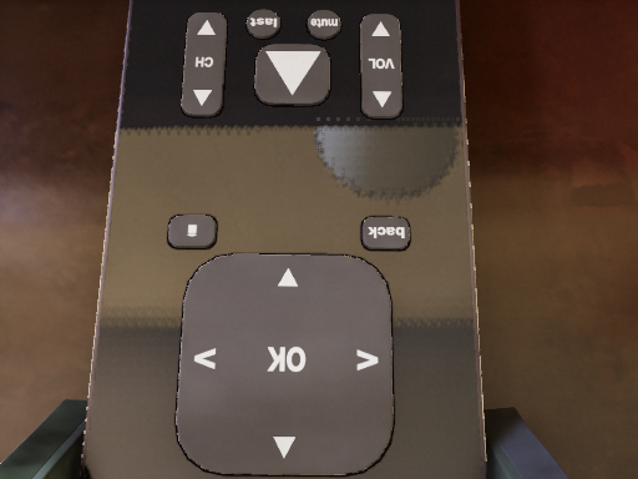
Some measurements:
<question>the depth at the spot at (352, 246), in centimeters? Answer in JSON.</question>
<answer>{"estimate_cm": 10.8}</answer>
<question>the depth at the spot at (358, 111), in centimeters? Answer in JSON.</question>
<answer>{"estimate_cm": 11.5}</answer>
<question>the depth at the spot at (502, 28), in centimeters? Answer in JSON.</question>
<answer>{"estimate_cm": 19.1}</answer>
